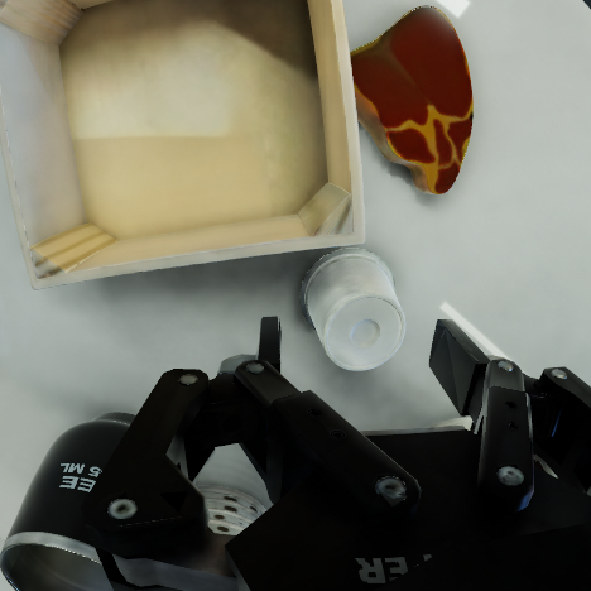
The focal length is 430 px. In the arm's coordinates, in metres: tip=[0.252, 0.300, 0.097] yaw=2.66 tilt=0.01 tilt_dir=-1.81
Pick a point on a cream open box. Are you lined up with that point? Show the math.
Cream open box: at (130, 109)
Where the gripper would land: (352, 330)
Gap right in the image ≈ -0.102 m
Gap up in the image ≈ 0.096 m
Image right, in the arm's axes = (cos(yaw), sin(yaw)) = (cos(2.66), sin(2.66)) = (-0.886, 0.463)
Image up, in the arm's axes = (-sin(yaw), cos(yaw)) = (-0.463, -0.886)
Move = gap right · image right + gap up · image up = -0.102 · (-0.886, 0.463) + 0.096 · (-0.463, -0.886) = (0.046, -0.132) m
New position = tip + move = (0.252, 0.300) + (0.046, -0.132) = (0.298, 0.168) m
Distance to move = √(0.046² + (-0.132)²) = 0.140 m
Lined up (within 0.02 m)? 0.140 ≥ 0.02, so no
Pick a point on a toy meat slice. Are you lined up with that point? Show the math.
Toy meat slice: at (390, 78)
Where the gripper would land: (352, 330)
Gap right in the image ≈ 0.020 m
Gap up in the image ≈ 0.109 m
Image right, in the arm's axes = (cos(yaw), sin(yaw)) = (cos(2.66), sin(2.66)) = (-0.886, 0.463)
Image up, in the arm's axes = (-sin(yaw), cos(yaw)) = (-0.463, -0.886)
Move = gap right · image right + gap up · image up = 0.020 · (-0.886, 0.463) + 0.109 · (-0.463, -0.886) = (-0.068, -0.087) m
New position = tip + move = (0.252, 0.300) + (-0.068, -0.087) = (0.184, 0.213) m
Distance to move = √((-0.068)² + (-0.087)²) = 0.110 m
Lined up (within 0.02 m)? 0.110 ≥ 0.02, so no
